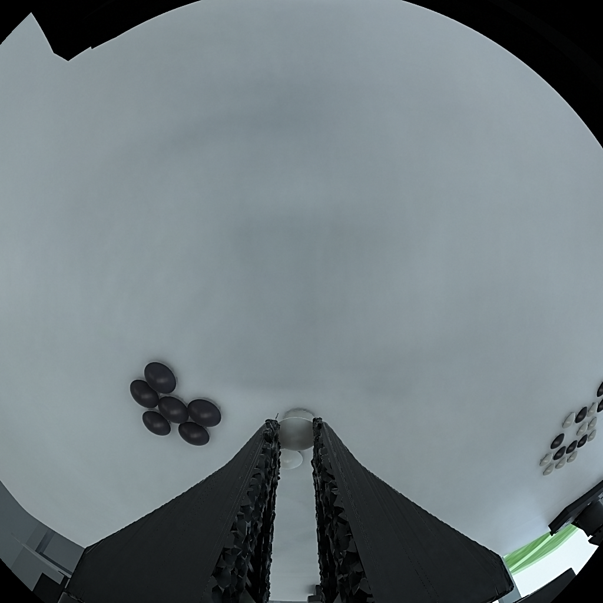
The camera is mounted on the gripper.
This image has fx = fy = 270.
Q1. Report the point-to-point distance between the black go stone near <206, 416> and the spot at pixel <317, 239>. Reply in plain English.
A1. From the black go stone near <206, 416> to the spot at pixel <317, 239> it is 9.7 cm.

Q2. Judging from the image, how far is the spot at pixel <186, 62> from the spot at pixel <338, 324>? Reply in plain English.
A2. A straight line from the spot at pixel <186, 62> to the spot at pixel <338, 324> would be 13.6 cm long.

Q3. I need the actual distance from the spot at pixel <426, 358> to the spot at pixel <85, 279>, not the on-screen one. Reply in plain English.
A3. The Euclidean distance from the spot at pixel <426, 358> to the spot at pixel <85, 279> measures 17.2 cm.

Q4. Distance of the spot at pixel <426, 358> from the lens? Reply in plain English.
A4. The spot at pixel <426, 358> has a depth from the camera of 11.8 cm.

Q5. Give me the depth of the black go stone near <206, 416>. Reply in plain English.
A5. From the viewpoint of this photo, the black go stone near <206, 416> is 12.0 cm away.

